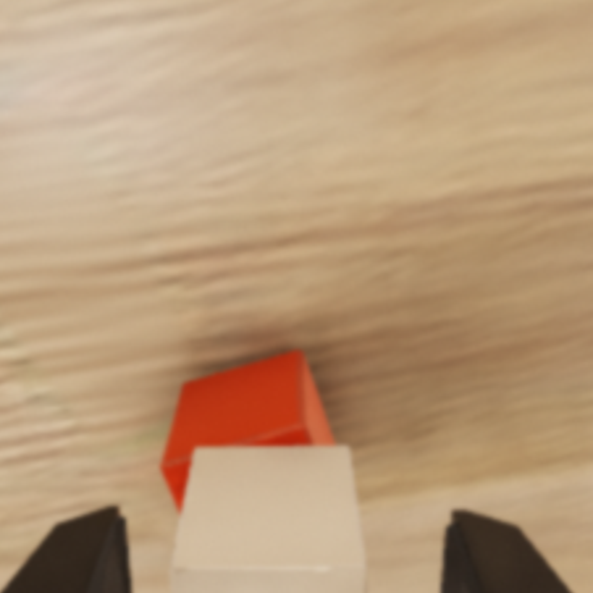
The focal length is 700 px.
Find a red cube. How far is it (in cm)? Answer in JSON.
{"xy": [232, 402], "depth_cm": 14.5}
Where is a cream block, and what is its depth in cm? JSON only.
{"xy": [279, 507], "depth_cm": 11.4}
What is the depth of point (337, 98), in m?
0.143
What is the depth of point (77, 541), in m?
0.105
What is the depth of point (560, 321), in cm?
15.8
